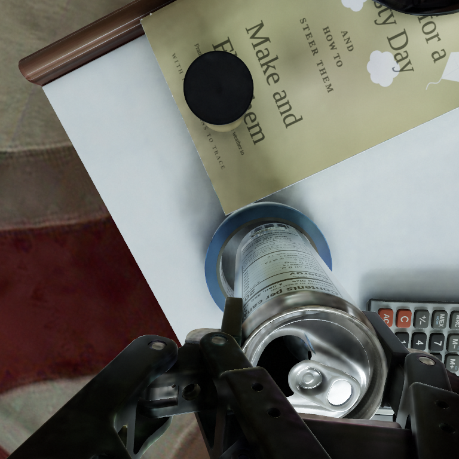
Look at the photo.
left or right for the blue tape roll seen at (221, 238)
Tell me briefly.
Easy: left.

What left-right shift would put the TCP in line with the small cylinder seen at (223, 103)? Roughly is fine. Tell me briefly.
3 centimetres left, roughly.

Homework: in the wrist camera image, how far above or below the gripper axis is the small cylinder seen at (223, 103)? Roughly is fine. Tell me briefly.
The small cylinder seen at (223, 103) is 10 centimetres up.

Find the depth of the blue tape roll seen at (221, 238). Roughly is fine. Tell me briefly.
The camera is 27 centimetres from the blue tape roll seen at (221, 238).

